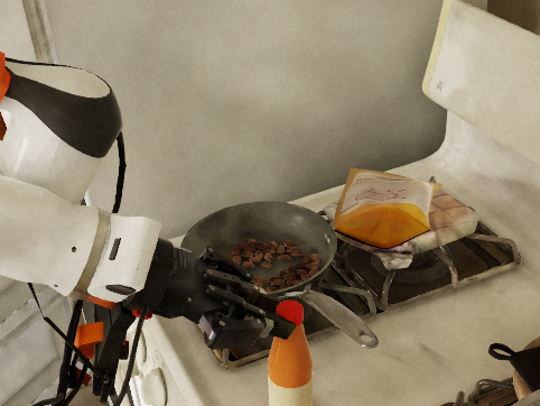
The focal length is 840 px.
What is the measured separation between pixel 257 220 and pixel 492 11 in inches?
24.87

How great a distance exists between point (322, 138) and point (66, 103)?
622 millimetres

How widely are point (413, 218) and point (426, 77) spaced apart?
30.5cm

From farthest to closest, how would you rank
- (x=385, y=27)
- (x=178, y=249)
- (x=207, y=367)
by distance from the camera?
(x=385, y=27) > (x=207, y=367) > (x=178, y=249)

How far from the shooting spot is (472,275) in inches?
46.54

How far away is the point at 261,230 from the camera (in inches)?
46.97

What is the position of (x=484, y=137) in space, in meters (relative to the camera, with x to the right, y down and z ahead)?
(0.327, -0.100, 1.304)

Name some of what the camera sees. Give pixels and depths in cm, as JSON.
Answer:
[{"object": "grate", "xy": [356, 280], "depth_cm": 114.7}, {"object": "mango pouch", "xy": [391, 203], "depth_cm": 111.8}, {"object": "pan", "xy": [289, 228], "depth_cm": 118.5}]

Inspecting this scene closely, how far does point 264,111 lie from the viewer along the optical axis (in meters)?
1.258

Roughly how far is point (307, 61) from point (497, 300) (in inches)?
17.12

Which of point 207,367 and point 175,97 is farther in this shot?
point 175,97

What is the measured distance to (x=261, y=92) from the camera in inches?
48.83

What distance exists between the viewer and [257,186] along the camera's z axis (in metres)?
1.318

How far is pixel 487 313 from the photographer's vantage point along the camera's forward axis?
1086 millimetres

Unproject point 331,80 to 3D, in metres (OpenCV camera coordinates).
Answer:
(0.092, -0.185, 1.280)

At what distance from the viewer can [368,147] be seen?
4.499 feet

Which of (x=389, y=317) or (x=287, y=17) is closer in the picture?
(x=389, y=317)

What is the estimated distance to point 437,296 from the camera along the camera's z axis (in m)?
1.120
